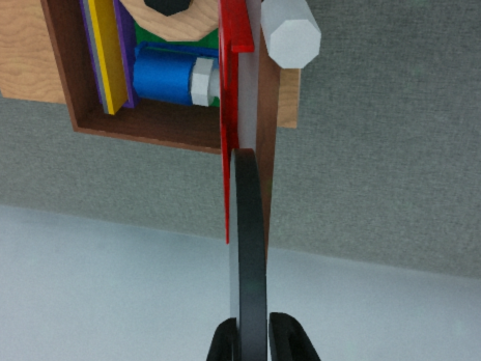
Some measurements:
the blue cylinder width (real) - 34 mm
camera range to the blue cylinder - 277 mm
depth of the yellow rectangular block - 275 mm
